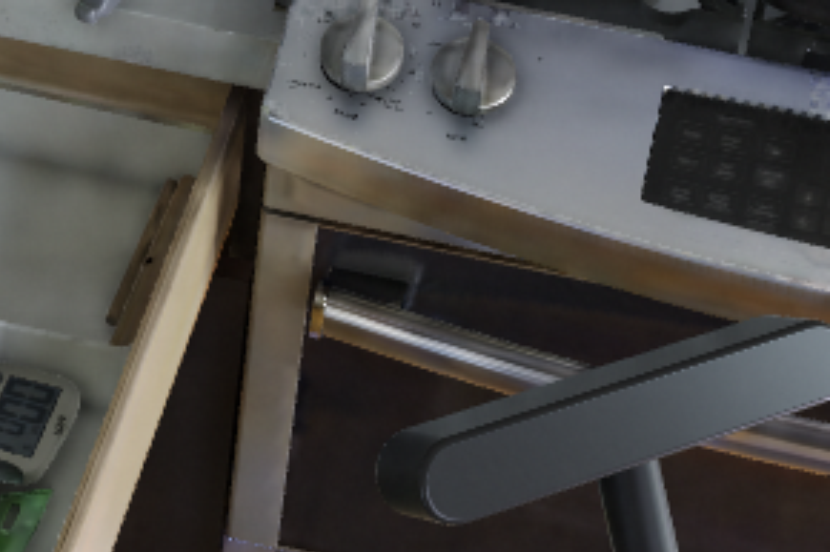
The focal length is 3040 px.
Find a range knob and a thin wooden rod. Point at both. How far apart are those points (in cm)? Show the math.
Range knob: pixel (367, 41), depth ≈ 181.4 cm
Thin wooden rod: pixel (173, 184), depth ≈ 200.7 cm
Offset in the image plane ≈ 13.2 cm
Depth offset = 200.7 - 181.4 = 19.3 cm
Distance = √(offset in the image plane² + depth offset²) = √(13.2² + 19.3²) = 23.4 cm
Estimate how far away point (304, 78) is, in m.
1.843
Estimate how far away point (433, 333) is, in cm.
189.3
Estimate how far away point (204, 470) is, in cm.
217.2
